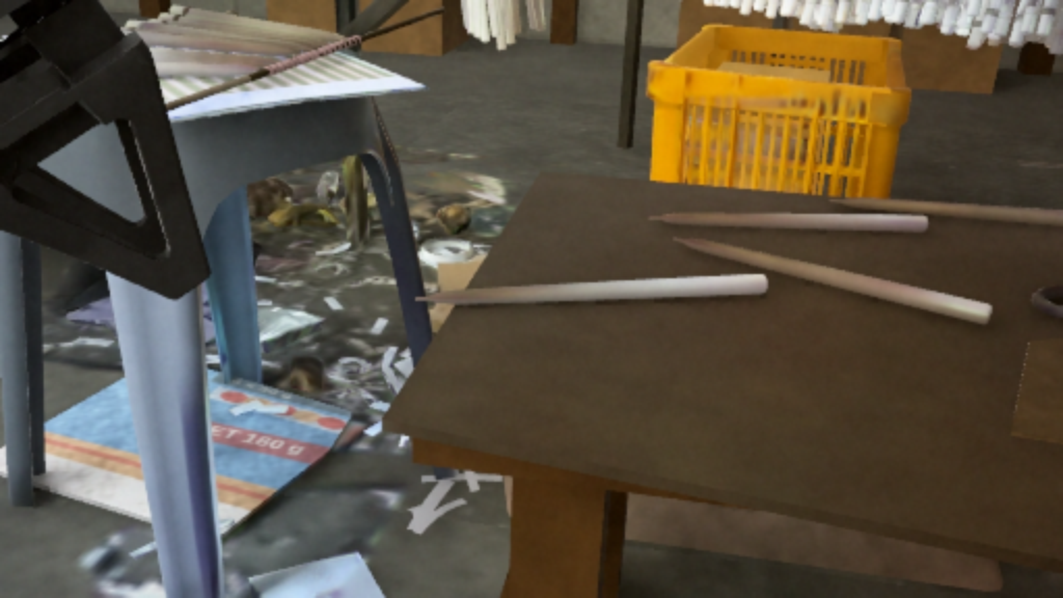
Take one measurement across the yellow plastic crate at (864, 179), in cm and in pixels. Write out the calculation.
True span: about 30.6 cm
Opposite edges: (654, 100), (906, 120)
Span in the image = sqrt((906 - 654)^2 + (120 - 100)^2) = 253 px
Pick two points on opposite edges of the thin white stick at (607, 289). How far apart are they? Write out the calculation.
True span: about 20.6 cm
Opposite edges: (415, 298), (767, 283)
Span in the image = sqrt((767 - 415)^2 + (298 - 283)^2) = 352 px
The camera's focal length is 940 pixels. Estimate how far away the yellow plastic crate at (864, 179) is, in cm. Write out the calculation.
Depth = focal length * true span / span in the image = 940 * 30.6 / 253 = 113.7 cm
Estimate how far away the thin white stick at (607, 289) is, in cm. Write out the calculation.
Depth = focal length * true span / span in the image = 940 * 20.6 / 352 = 55.0 cm
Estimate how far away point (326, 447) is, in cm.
99.6
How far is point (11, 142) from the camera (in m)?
0.240
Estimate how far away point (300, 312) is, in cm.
127.3
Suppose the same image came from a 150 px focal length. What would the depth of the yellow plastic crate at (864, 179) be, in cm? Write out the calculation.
Depth = focal length * true span / span in the image = 150 * 30.6 / 253 = 18.1 cm
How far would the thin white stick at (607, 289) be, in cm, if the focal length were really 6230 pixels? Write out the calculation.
Depth = focal length * true span / span in the image = 6230 * 20.6 / 352 = 364.6 cm
